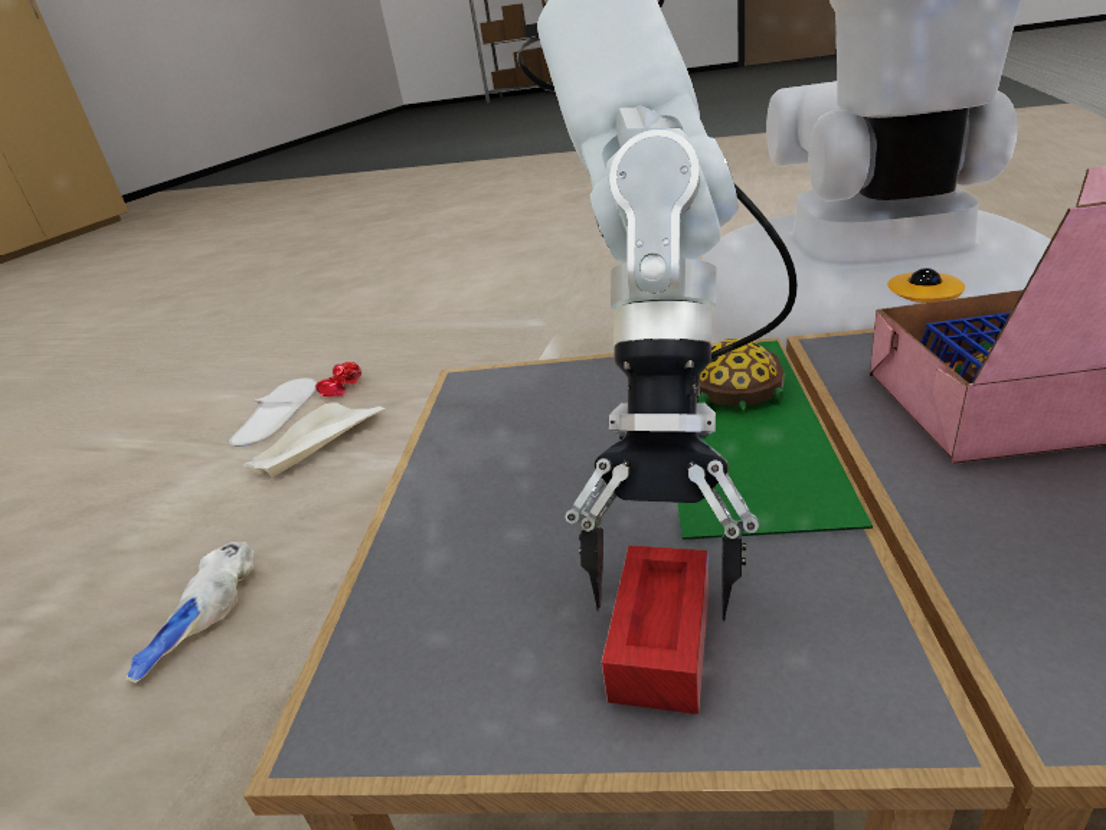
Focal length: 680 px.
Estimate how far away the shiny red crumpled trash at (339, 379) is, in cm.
156.3
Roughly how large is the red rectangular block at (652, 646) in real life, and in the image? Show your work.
True span: about 12.0 cm
Opposite edges: (648, 707), (661, 547)
Apparent span = sqrt((661 - 648)^2 + (707 - 547)^2) = 161 px
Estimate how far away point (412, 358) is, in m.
1.64
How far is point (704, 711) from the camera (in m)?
0.45
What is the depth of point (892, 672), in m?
0.46
